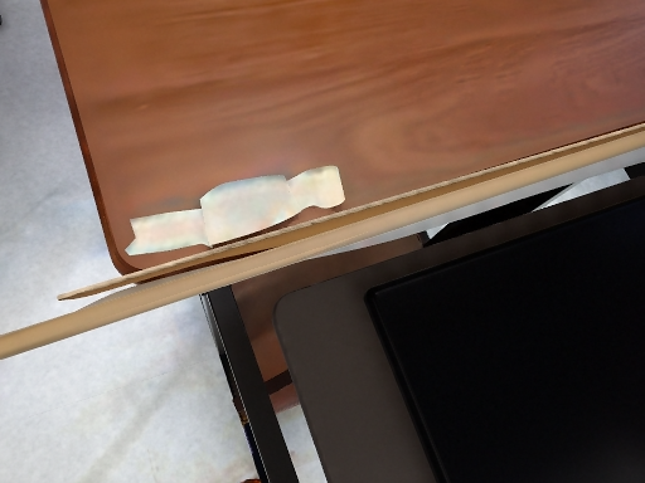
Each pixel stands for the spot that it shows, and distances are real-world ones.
As the crow flies, point (245, 10) to point (273, 257) is 26 cm.
Comparing the masking tape seen at (153, 233) with the large brown cardboard sheet seen at (484, 198), the nearer to the camera is the large brown cardboard sheet.
Going straight from point (103, 194) to point (169, 84) covers 8 cm.
From where the picture was taken, point (95, 111) is about 25 cm away.
The scene depth at point (281, 355) is 90 cm.
Out of point (273, 257) and point (169, 84), closest to the camera is point (273, 257).
A string stretched from the masking tape seen at (153, 233) to the large brown cardboard sheet seen at (484, 198) would measure 18 cm.
